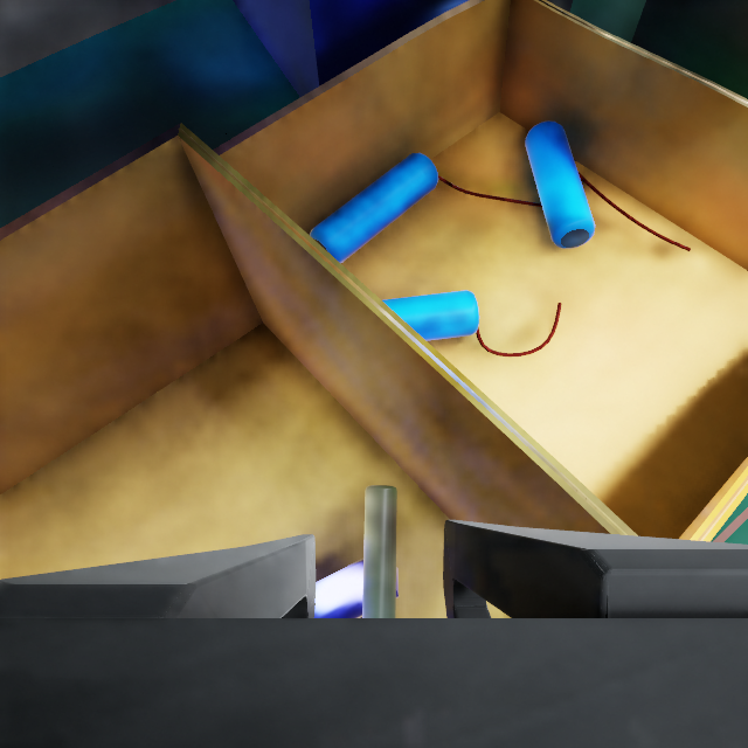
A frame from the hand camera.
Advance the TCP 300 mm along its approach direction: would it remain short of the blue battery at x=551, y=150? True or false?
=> False.
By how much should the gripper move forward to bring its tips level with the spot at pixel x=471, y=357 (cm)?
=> 9.6 cm.
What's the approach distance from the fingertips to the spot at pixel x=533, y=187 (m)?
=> 0.142 m.
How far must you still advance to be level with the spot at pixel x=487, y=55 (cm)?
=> 14.0 cm.
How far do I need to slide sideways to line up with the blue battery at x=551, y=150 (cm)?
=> Right 6.7 cm.
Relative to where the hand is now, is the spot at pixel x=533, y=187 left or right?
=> Right.
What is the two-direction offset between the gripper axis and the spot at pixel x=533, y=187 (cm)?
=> Right 6.4 cm, up 9.1 cm.
